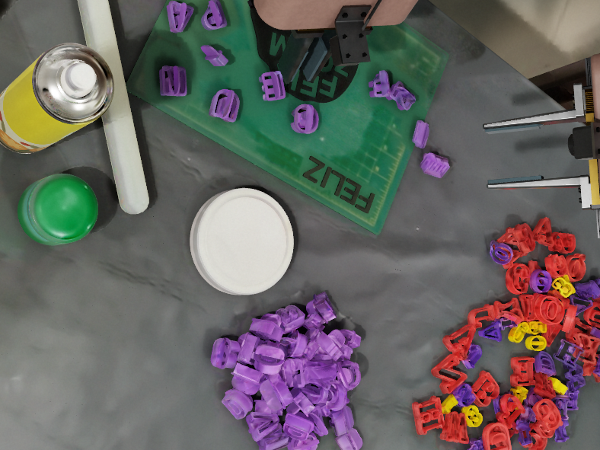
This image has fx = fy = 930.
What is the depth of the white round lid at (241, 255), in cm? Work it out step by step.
Actual size ≈ 10.0 cm
Endpoints: (241, 188), (241, 294)
Apparent size = 294 - 188 = 106 px
Distance = focal length · actual size / apparent size = 930 · 10.0 / 106 = 87.7 cm
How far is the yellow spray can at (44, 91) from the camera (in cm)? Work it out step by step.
Actual size ≈ 5.7 cm
Endpoints: (28, 67), (72, 133)
Apparent size = √((72 - 28)² + (133 - 67)²) = 79 px
Distance = focal length · actual size / apparent size = 930 · 5.7 / 79 = 67.1 cm
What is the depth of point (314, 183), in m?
0.928
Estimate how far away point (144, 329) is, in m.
0.839
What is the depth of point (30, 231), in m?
0.777
